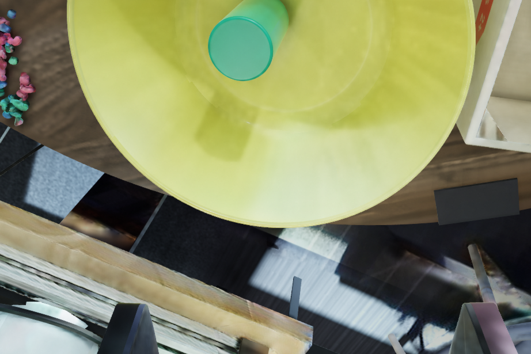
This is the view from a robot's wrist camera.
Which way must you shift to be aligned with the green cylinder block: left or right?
left
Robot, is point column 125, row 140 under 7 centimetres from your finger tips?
nope
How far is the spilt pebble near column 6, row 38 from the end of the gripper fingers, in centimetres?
26.1 centimetres
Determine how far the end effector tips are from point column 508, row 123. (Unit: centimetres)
16.1 centimetres
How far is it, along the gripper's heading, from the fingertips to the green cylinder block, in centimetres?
11.2 centimetres
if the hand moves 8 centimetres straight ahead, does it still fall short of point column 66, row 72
yep
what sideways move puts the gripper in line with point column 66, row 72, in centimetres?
left: 14.3 centimetres
